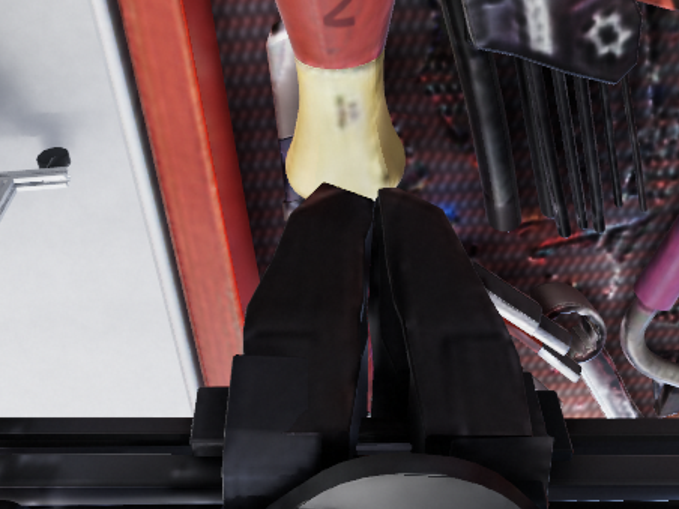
Is the point at column 454, row 344 less than 6.9 cm from the camera?
no

Is the point at column 588, row 437 less than 6.9 cm from the camera?
no

Is the point at column 522, row 439 less than 5 cm from the camera?
no

Is the point at column 247, row 346 less than 5 cm from the camera?
no

